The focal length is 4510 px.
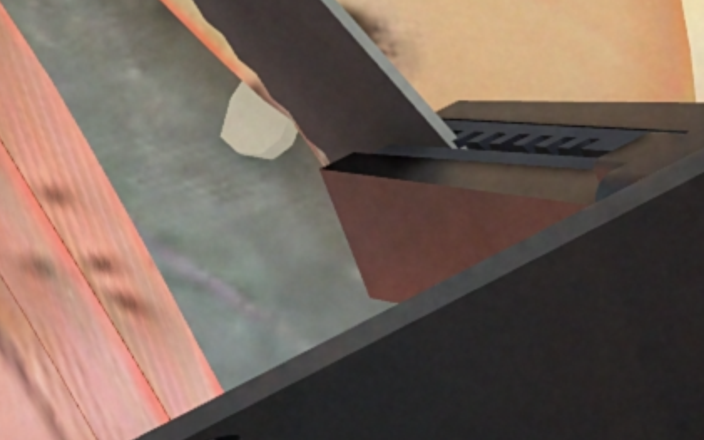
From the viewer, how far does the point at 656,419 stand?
23.2cm

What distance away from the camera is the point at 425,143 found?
388 mm

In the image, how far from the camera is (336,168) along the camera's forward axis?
39.0 centimetres

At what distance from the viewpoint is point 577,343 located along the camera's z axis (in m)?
0.250

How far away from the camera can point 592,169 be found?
355 millimetres

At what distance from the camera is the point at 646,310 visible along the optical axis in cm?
25.2

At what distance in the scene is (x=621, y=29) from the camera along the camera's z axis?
1.610 feet

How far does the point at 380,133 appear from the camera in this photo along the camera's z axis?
0.395 m
